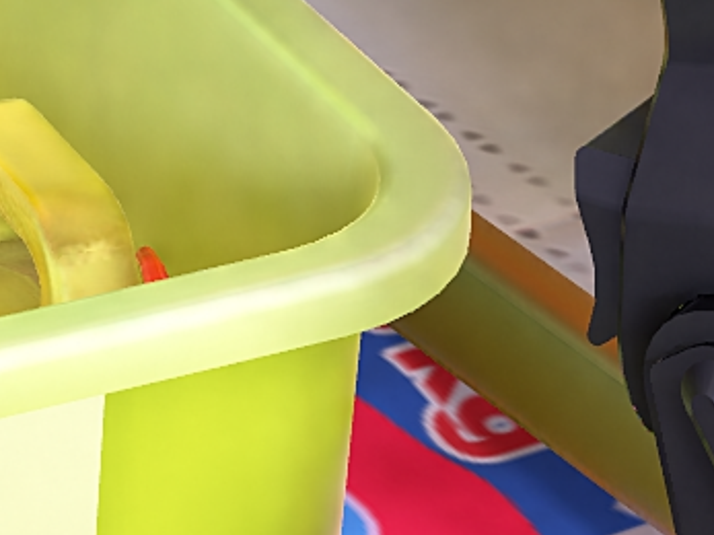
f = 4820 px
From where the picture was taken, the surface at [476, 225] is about 150.8 cm away.
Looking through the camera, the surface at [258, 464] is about 112.0 cm away.
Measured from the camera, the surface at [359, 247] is 109.3 cm away.
